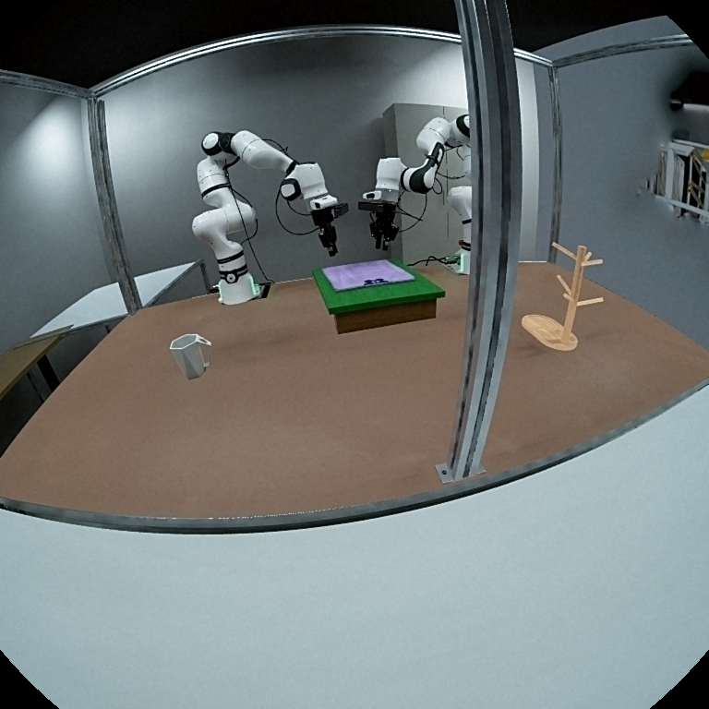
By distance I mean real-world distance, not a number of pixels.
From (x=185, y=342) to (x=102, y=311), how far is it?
56.40 inches

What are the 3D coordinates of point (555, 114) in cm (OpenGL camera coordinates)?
(106.6, 127.2, -110.6)

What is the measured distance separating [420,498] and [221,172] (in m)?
1.297

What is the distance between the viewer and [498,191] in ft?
0.832

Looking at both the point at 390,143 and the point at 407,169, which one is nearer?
the point at 407,169

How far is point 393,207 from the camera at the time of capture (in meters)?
1.085

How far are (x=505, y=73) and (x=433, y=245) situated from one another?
108.42 inches

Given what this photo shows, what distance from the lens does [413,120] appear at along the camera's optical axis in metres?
2.168

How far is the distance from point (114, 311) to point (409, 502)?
194.4 centimetres

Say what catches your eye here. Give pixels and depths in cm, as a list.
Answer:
- board [413,307]: 95.7 cm
- folded purple cloth [361,270]: 115.4 cm
- wooden rack [556,341]: 78.8 cm
- grey cup [182,352]: 73.4 cm

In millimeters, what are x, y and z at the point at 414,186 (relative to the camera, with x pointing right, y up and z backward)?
(218, 609, -1025)

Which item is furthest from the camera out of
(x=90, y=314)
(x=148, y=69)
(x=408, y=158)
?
(x=408, y=158)

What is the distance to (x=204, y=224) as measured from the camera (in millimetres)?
1020

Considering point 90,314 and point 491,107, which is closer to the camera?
point 491,107

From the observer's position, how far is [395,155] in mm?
2386

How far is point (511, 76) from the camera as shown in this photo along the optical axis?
0.192m

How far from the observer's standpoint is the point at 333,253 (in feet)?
3.699

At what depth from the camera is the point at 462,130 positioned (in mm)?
1030
